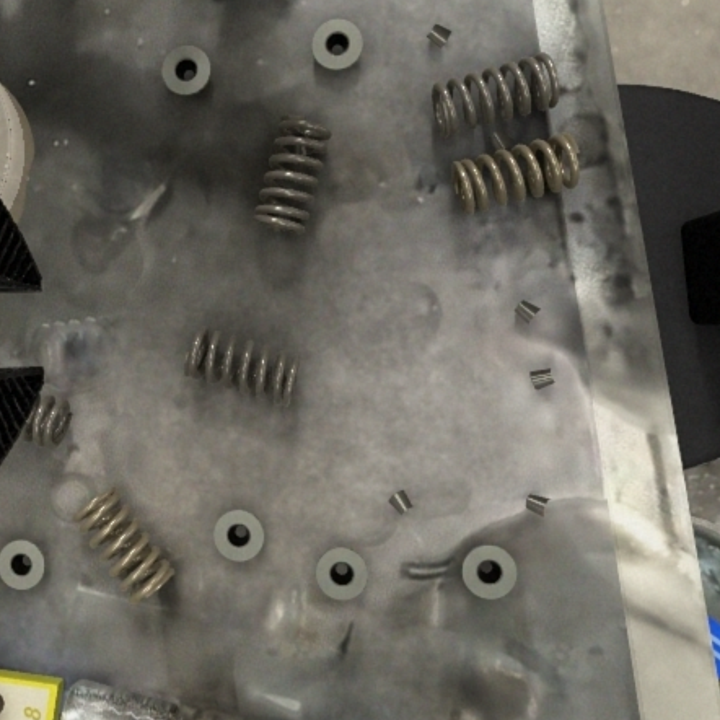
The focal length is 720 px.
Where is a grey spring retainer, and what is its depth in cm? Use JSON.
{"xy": [346, 33], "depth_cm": 35.1}
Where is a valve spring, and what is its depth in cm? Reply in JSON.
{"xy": [294, 124], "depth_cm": 33.6}
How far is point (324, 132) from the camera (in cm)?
33.9
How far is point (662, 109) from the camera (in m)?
1.022
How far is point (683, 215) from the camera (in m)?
1.015
